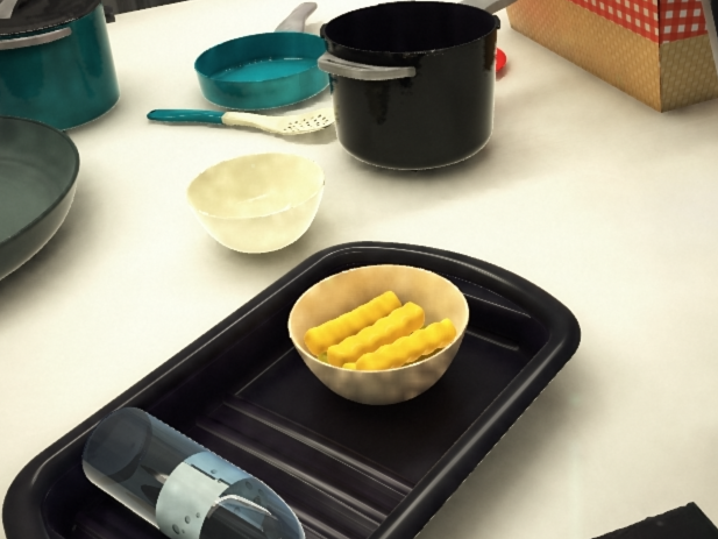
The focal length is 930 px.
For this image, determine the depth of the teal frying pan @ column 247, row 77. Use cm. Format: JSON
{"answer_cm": 79.0}
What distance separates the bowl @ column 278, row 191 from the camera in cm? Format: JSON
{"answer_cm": 58.4}
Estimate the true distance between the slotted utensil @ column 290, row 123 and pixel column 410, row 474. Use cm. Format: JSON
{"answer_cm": 37.5}
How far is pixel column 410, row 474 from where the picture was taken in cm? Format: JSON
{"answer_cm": 39.0}
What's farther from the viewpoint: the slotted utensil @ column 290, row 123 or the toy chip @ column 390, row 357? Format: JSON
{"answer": "slotted utensil"}
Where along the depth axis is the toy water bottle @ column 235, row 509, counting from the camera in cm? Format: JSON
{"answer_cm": 33.8}
